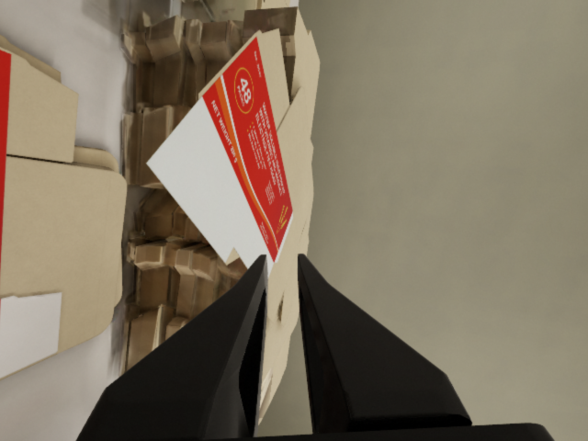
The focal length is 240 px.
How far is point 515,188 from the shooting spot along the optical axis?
3.865ft

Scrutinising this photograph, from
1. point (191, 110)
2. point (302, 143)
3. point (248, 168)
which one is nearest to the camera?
point (191, 110)

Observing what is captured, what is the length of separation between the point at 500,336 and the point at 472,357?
0.177 m

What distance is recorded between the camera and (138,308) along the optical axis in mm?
414

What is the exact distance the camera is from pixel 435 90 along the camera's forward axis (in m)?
1.233

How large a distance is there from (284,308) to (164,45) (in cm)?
44.0

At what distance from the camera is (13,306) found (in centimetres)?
25.2

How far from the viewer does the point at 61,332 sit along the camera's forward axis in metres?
0.302

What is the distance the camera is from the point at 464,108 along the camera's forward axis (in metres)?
1.206

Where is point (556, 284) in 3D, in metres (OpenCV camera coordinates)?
(1.247, 0.303, 1.169)

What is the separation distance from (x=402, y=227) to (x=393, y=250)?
5.36 inches

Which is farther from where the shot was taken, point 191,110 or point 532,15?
point 532,15

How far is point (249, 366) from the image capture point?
87 millimetres

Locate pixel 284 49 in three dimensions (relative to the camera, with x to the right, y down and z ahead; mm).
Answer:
(-13, -222, 316)

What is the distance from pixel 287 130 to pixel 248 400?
278 millimetres

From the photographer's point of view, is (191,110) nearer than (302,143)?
Yes

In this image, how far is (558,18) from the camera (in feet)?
3.544
